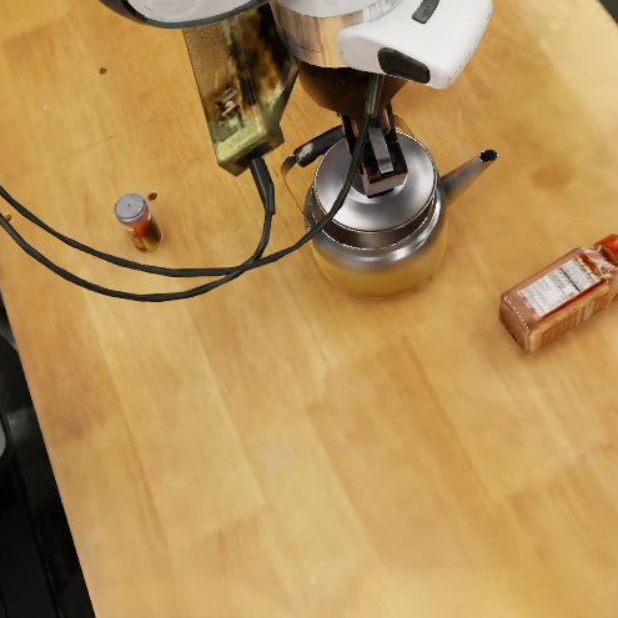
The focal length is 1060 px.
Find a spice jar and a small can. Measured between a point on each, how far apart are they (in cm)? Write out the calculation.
Spice jar: pixel (572, 275), depth ≈ 80.0 cm
Small can: pixel (124, 210), depth ≈ 86.7 cm
Gap across the image ≈ 35.4 cm
Depth gap = 86.7 - 80.0 = 6.7 cm
Straight-line distance = √(gap across the image² + depth gap²) = √(35.4² + 6.7²) = 36.0 cm
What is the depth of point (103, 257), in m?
0.57
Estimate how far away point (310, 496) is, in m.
0.79
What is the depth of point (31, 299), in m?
0.91
